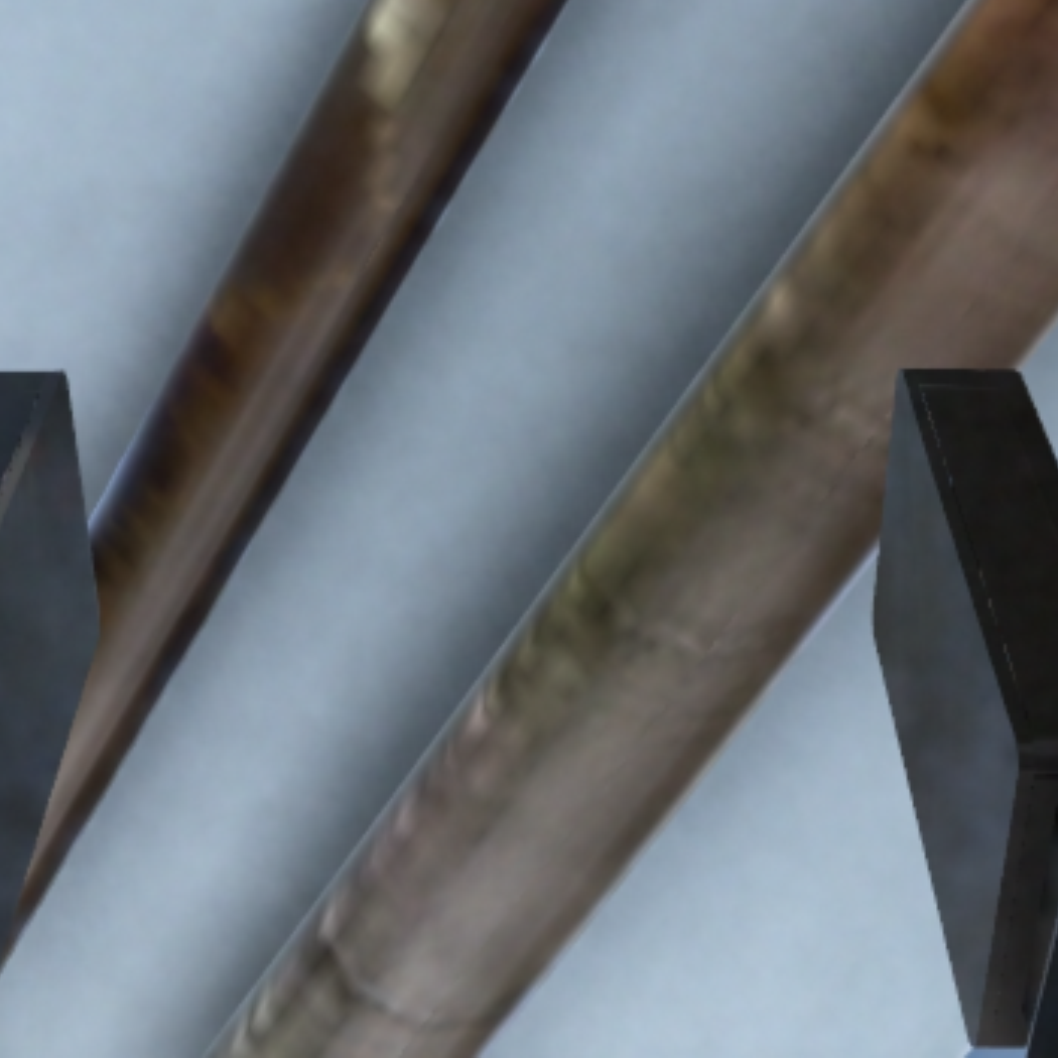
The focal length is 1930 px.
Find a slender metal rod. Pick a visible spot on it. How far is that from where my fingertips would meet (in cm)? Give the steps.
Where the fingertips would meet: pixel (483, 456), depth ≈ 13.5 cm
Slender metal rod: pixel (418, 128), depth ≈ 15.9 cm
Ahead = object depth − fingertip depth = 15.9 − 13.5 = 2.4 cm
Right of the fingertips ≈ -0.6 cm
Down from the fingertips ≈ -2.5 cm
Total distance = √(ahead² + right² + down²) = √(2.4² + (-0.6)² + (-2.5)²) = 3.5 cm
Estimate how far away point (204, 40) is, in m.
0.170
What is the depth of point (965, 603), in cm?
10.6
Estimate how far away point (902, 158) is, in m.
0.156
